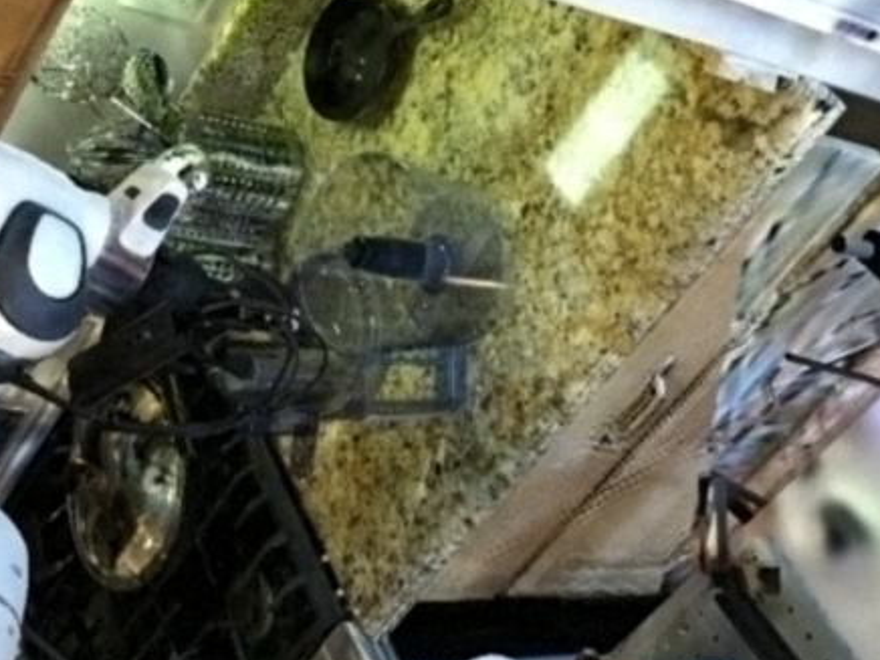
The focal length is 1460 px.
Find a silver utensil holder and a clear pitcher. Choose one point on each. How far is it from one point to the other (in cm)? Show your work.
Silver utensil holder: at (283, 186), depth: about 177.2 cm
Clear pitcher: at (471, 231), depth: about 144.2 cm
Gap across the image: about 19.9 cm
Depth gap = 177.2 - 144.2 = 33.0 cm
Total distance = sqrt(gap across the image^2 + depth gap^2) = sqrt(19.9^2 + 33.0^2) = 38.5 cm
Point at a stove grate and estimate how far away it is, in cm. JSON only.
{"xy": [259, 459], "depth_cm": 173.4}
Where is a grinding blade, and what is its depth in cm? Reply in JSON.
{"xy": [360, 257], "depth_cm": 145.8}
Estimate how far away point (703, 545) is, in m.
1.25
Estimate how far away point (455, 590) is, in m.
1.61
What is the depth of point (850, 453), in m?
1.21
